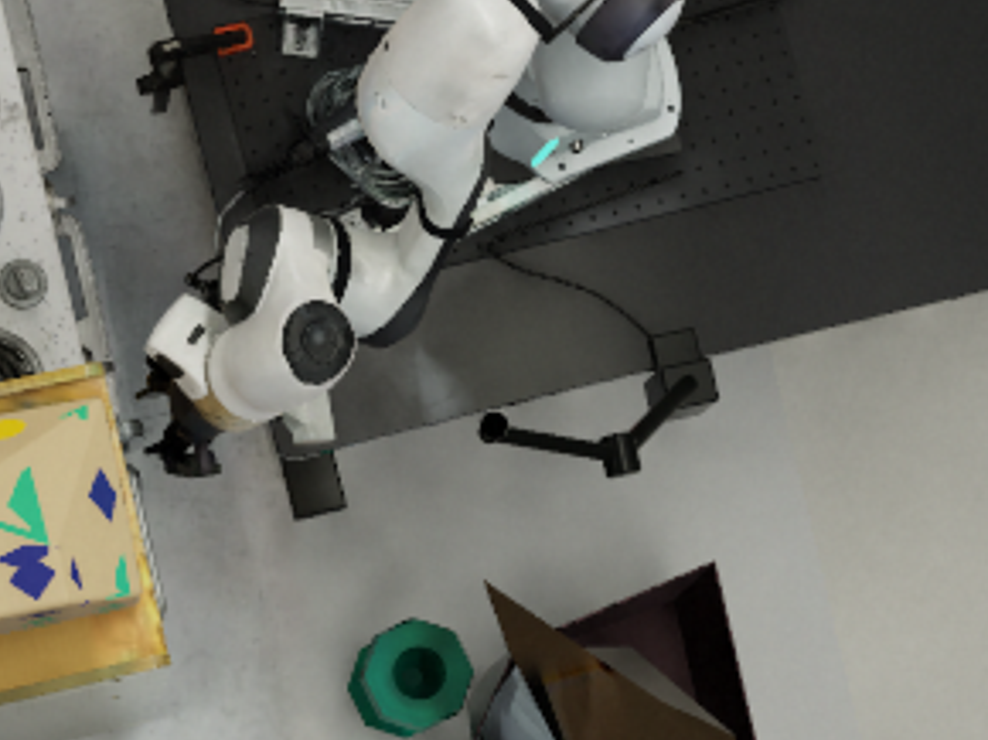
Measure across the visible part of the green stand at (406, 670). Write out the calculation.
Real size ≈ 12.7 cm
Edge pixels: (386, 630), (434, 726)
Size in the image = √((434 − 386)² + (726 − 630)²) = 107 px
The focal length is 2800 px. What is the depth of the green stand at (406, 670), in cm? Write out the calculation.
Distance from the camera = focal length × real size ÷ size in the image = 2800 × 12.7 ÷ 107 = 332.3 cm
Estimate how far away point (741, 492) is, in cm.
366.6
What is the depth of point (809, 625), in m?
3.65
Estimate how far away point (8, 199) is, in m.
3.01
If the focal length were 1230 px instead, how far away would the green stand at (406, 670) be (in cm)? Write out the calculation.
Distance from the camera = focal length × real size ÷ size in the image = 1230 × 12.7 ÷ 107 = 146.0 cm
